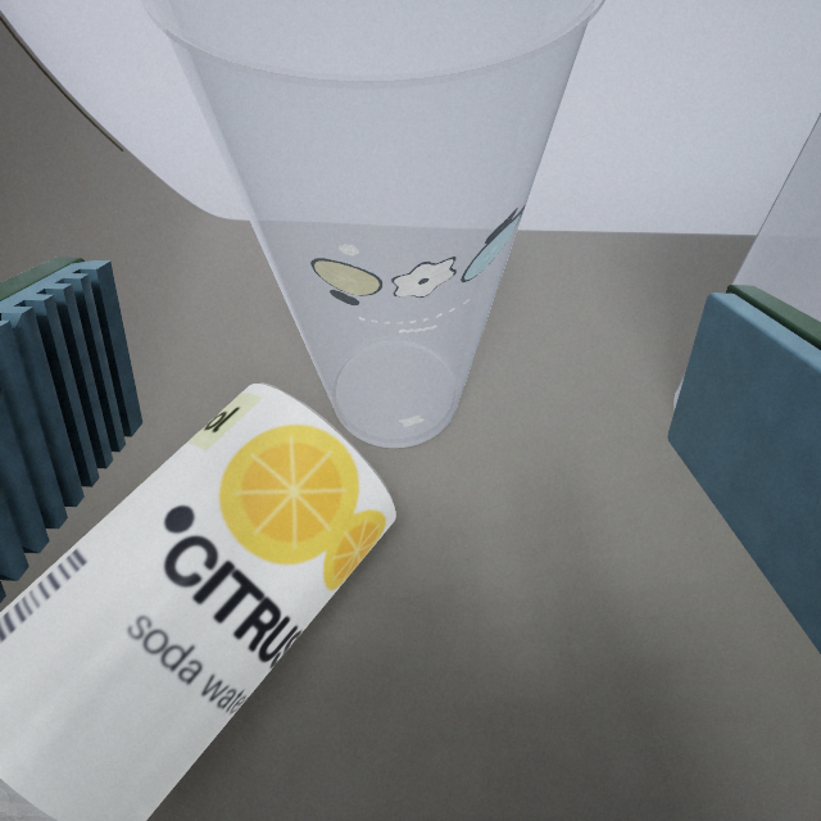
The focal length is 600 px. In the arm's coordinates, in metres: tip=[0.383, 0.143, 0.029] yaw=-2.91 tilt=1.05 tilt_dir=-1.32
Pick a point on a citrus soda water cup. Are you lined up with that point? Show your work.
Citrus soda water cup: at (230, 538)
Where the gripper would land if lowered straight down: (410, 595)
Offset right in the image ≈ -0.043 m
Offset up in the image ≈ -0.002 m
Image right, in the arm's axes = (cos(yaw), sin(yaw)) = (cos(-2.91), sin(-2.91)) = (-0.973, -0.230)
Image up, in the arm's axes = (-sin(yaw), cos(yaw)) = (0.230, -0.973)
Move = offset right × image right + offset up × image up = -0.043 × (-0.973, -0.230) + (-0.002) × (0.230, -0.973) = (0.041, 0.012) m
Target = tip + move = (0.383, 0.143) + (0.041, 0.012) = (0.424, 0.155) m
Distance to move = √(0.041² + 0.012²) = 0.043 m
Lined up (within 0.02 m)? 0.043 ≥ 0.02, so no
